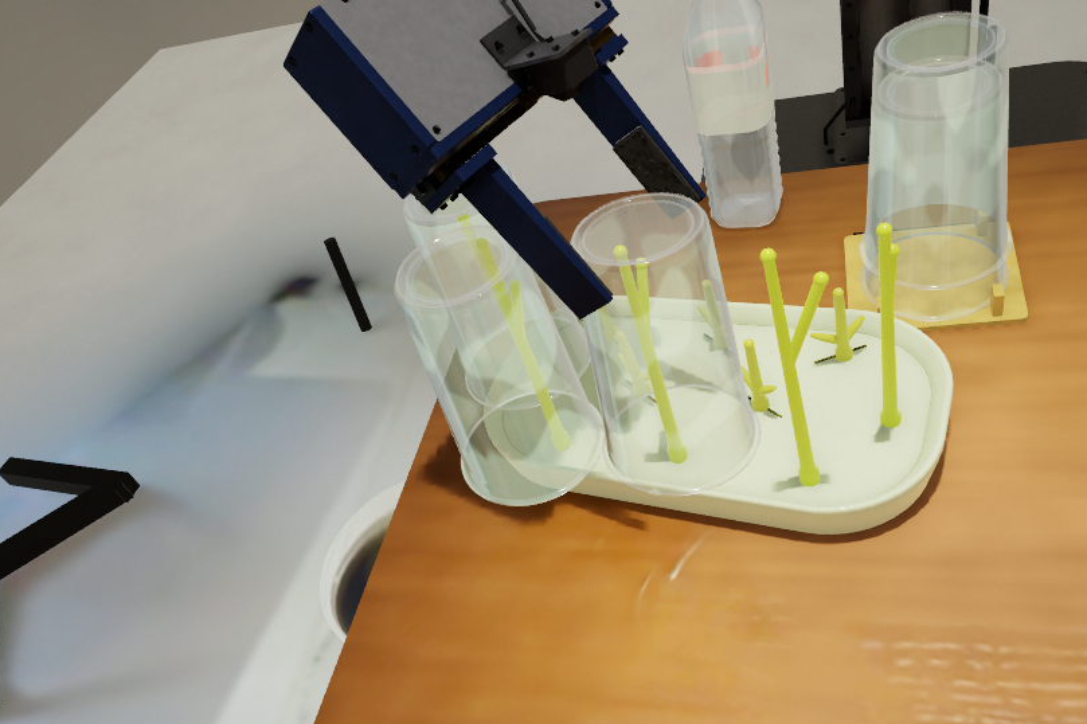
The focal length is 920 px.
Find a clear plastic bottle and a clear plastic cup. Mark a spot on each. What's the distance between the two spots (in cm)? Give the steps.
Clear plastic bottle: pixel (728, 164), depth ≈ 71.4 cm
Clear plastic cup: pixel (695, 370), depth ≈ 47.8 cm
Gap in the image plane ≈ 18.0 cm
Depth gap = 71.4 − 47.8 = 23.6 cm
Distance = √(gap in the image plane² + depth gap²) = √(18.0² + 23.6²) = 29.7 cm
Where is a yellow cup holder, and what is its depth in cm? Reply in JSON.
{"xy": [1012, 300], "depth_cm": 61.6}
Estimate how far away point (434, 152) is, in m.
0.405
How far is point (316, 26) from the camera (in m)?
0.396
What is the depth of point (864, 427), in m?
0.553
